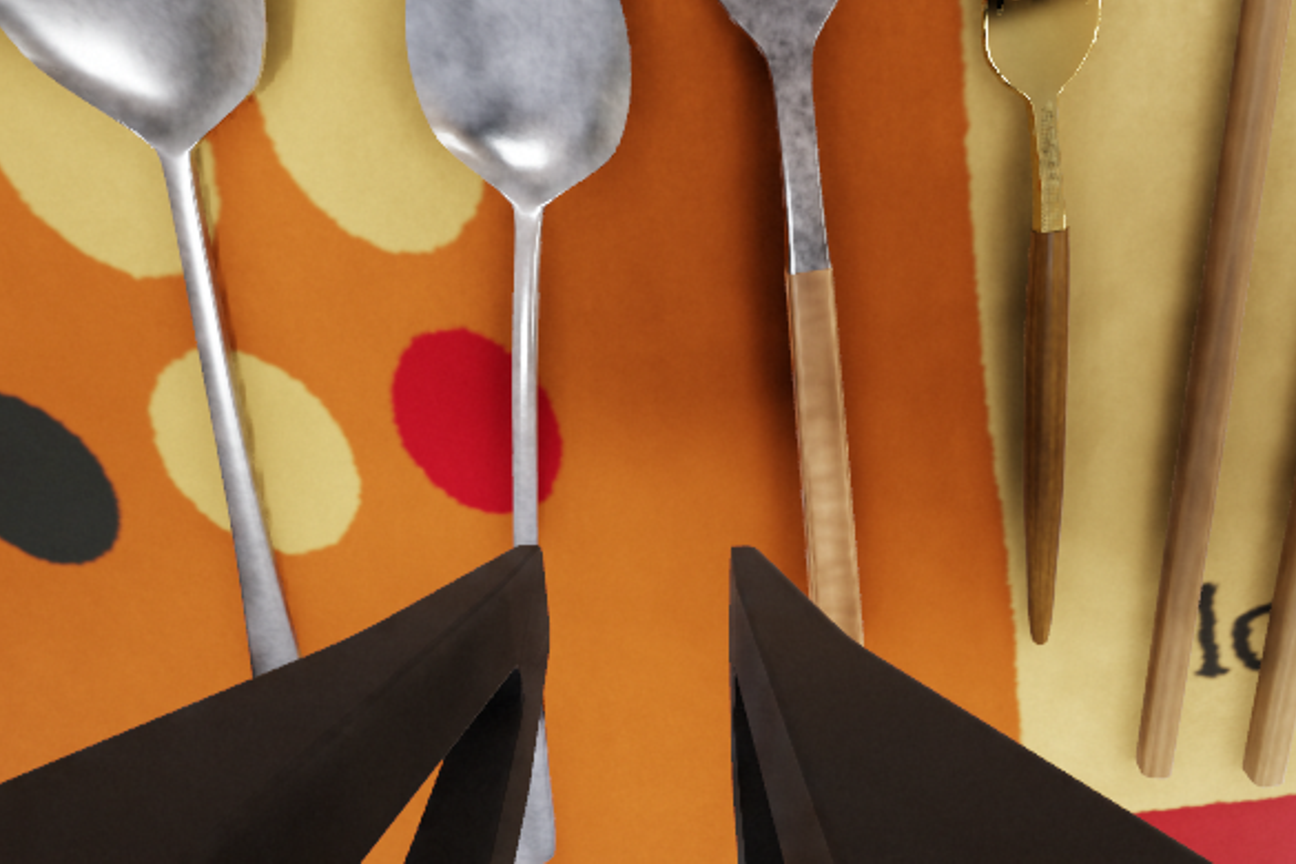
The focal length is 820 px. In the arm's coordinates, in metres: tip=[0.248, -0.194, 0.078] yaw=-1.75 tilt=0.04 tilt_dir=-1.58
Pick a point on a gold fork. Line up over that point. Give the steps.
Gold fork: pixel (1033, 58)
Going straight down, the gripper lands at: (649, 403)
Offset right in the image ≈ 0.060 m
Offset up in the image ≈ 0.058 m
Image right, in the arm's axes = (cos(yaw), sin(yaw)) = (cos(-1.75), sin(-1.75)) = (-0.178, -0.984)
Image up, in the arm's axes = (-sin(yaw), cos(yaw)) = (0.984, -0.178)
Move = offset right × image right + offset up × image up = 0.060 × (-0.178, -0.984) + 0.058 × (0.984, -0.178) = (0.046, -0.069) m
New position = tip + move = (0.248, -0.194) + (0.046, -0.069) = (0.294, -0.263) m
Length of the move = √(0.046² + (-0.069)²) = 0.083 m
Lined up to begin with (within 0.02 m)? 0.083 ≥ 0.02, so no
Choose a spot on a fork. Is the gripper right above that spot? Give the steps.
Fork: pixel (783, 14)
Going straight down, the gripper lands at: (649, 403)
Offset right in the image ≈ 0.021 m
Offset up in the image ≈ 0.064 m
Image right, in the arm's axes = (cos(yaw), sin(yaw)) = (cos(-1.75), sin(-1.75)) = (-0.178, -0.984)
Image up, in the arm's axes = (-sin(yaw), cos(yaw)) = (0.984, -0.178)
Move = offset right × image right + offset up × image up = 0.021 × (-0.178, -0.984) + 0.064 × (0.984, -0.178) = (0.059, -0.032) m
New position = tip + move = (0.248, -0.194) + (0.059, -0.032) = (0.307, -0.226) m
Length of the move = √(0.059² + (-0.032)²) = 0.067 m
Lined up (within 0.02 m)? 0.067 ≥ 0.02, so no
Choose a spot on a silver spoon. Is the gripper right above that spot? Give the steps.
Silver spoon: pixel (176, 76)
Going straight down, the gripper lands at: (649, 403)
Offset right in the image ≈ -0.069 m
Offset up in the image ≈ 0.056 m
Image right, in the arm's axes = (cos(yaw), sin(yaw)) = (cos(-1.75), sin(-1.75)) = (-0.178, -0.984)
Image up, in the arm's axes = (-sin(yaw), cos(yaw)) = (0.984, -0.178)
Move = offset right × image right + offset up × image up = -0.069 × (-0.178, -0.984) + 0.056 × (0.984, -0.178) = (0.067, 0.058) m
New position = tip + move = (0.248, -0.194) + (0.067, 0.058) = (0.315, -0.136) m
Length of the move = √(0.067² + 0.058²) = 0.089 m
Lined up (within 0.02 m)? 0.089 ≥ 0.02, so no
